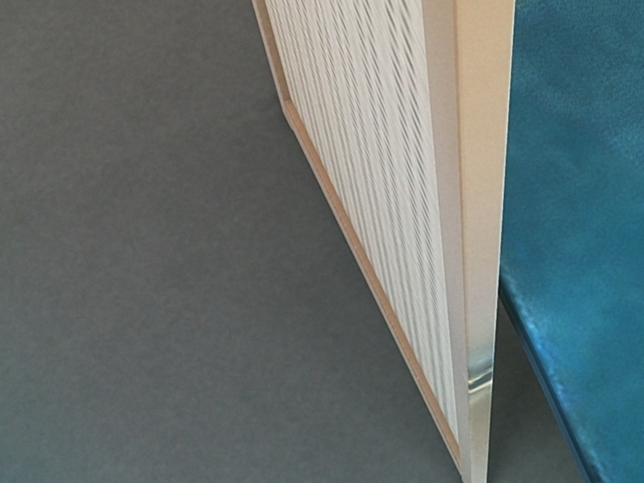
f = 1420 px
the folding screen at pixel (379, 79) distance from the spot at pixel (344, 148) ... 49.9 centimeters
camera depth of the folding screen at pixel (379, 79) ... 73.9 centimeters
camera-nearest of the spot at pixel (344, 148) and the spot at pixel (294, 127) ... the spot at pixel (344, 148)
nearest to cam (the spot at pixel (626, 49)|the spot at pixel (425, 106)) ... the spot at pixel (425, 106)
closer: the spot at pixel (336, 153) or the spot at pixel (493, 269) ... the spot at pixel (493, 269)
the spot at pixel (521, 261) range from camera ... 88.6 centimeters
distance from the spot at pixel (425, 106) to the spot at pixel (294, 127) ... 107.3 centimeters
